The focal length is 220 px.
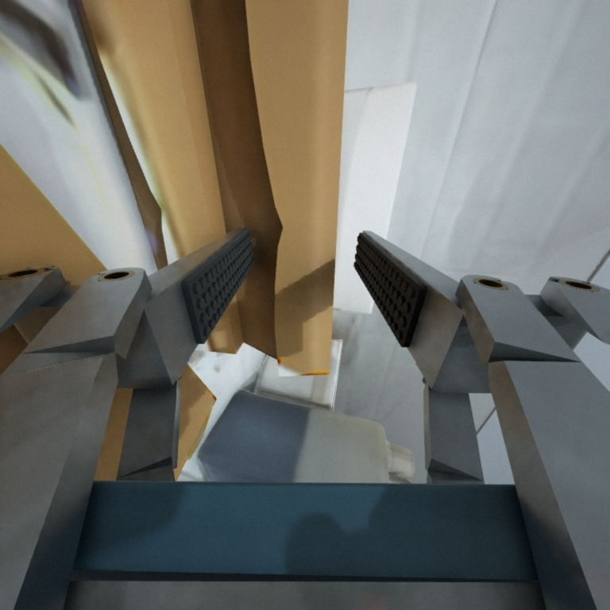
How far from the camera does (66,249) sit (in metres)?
0.064

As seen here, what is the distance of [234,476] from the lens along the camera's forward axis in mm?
211

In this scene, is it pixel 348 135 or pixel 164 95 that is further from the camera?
pixel 348 135

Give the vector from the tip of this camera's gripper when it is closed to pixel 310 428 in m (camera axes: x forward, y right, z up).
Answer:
(0.115, 0.007, -0.167)

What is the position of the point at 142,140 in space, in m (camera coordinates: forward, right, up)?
(0.099, -0.072, 0.073)

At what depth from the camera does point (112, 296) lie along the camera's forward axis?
36 millimetres

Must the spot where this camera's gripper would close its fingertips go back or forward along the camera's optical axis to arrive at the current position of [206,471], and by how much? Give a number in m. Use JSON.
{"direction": "forward", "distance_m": 0.097}

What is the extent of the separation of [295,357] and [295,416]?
152mm

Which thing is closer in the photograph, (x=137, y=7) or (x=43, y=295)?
(x=43, y=295)

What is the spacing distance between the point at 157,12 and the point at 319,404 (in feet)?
1.109

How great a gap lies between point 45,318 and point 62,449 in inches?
1.73

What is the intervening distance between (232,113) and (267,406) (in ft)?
0.883

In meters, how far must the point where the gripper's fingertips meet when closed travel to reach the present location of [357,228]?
0.169

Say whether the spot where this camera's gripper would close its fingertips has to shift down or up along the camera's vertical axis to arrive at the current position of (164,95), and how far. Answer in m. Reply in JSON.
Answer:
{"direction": "up", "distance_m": 0.052}

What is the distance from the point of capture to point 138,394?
52 millimetres

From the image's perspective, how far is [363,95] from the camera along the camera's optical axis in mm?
216

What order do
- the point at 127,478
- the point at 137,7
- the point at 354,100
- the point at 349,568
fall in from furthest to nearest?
the point at 354,100
the point at 137,7
the point at 127,478
the point at 349,568

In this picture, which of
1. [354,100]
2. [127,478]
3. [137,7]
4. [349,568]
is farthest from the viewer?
[354,100]

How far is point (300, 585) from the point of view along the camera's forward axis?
0.014 meters

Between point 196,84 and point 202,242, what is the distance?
0.215 feet

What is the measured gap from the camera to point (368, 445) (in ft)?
0.746

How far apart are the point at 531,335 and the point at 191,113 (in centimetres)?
13.1

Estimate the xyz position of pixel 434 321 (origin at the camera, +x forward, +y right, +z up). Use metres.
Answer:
(0.054, 0.031, -0.004)

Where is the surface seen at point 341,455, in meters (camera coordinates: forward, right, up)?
(0.218, 0.035, -0.148)

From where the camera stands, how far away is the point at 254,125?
9.6 centimetres

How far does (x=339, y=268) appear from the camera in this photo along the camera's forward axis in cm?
30.1

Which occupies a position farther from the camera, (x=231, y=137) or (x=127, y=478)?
(x=231, y=137)
